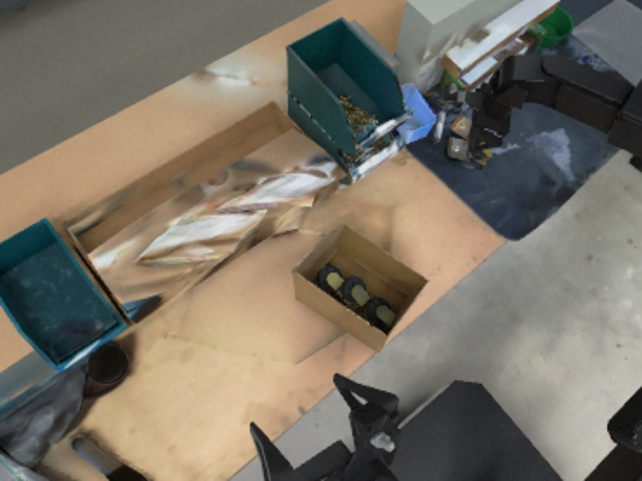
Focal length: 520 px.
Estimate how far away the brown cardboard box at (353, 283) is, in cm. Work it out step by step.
Real size ≈ 21.6 cm
Edges: (307, 252), (403, 317)
Size in pixels = √((403 - 307)² + (317 - 252)²) = 116 px
Distance from the camera = focal length · real size / size in pixels = 520 · 21.6 / 116 = 96.8 cm
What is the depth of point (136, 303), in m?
0.885
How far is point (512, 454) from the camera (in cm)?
166.9
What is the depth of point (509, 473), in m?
1.646
